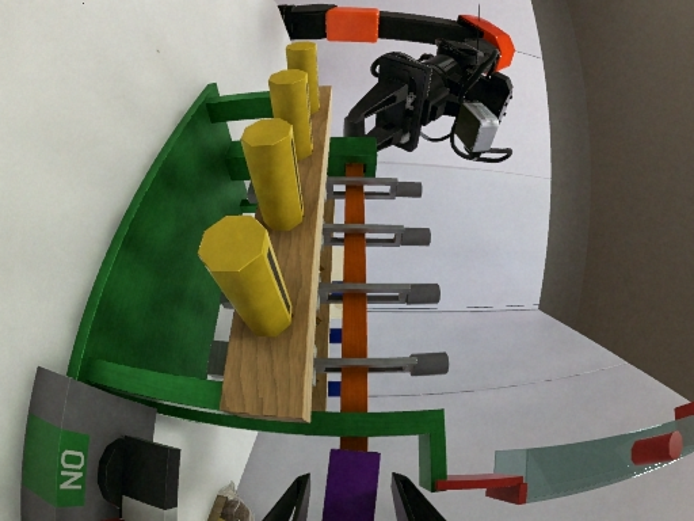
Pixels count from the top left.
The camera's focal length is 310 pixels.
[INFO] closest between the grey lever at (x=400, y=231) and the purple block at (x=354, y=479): The purple block.
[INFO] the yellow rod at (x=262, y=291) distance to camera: 7.6 centimeters.
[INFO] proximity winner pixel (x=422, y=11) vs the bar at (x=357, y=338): The bar at (x=357, y=338).
